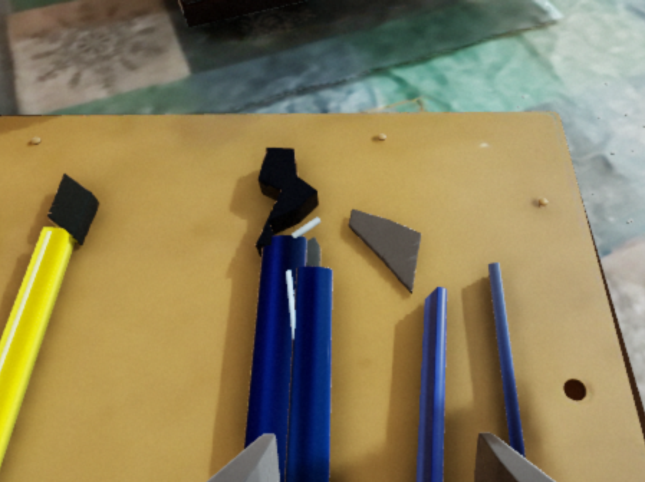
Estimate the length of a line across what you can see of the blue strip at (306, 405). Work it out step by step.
Physical size ≈ 1.4 cm
Endpoints: (288, 404), (330, 407)
Size in the image = √((330 − 288)² + (407 − 404)²) = 42 px
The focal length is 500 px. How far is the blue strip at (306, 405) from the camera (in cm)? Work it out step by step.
Distance from the camera = focal length × physical size ÷ size in the image = 500 × 1.4 ÷ 42 = 16.7 cm
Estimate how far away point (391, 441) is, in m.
0.173
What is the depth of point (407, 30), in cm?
31.8
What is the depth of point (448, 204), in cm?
22.3
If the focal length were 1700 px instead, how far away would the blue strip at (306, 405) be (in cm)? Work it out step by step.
Distance from the camera = focal length × physical size ÷ size in the image = 1700 × 1.4 ÷ 42 = 56.7 cm
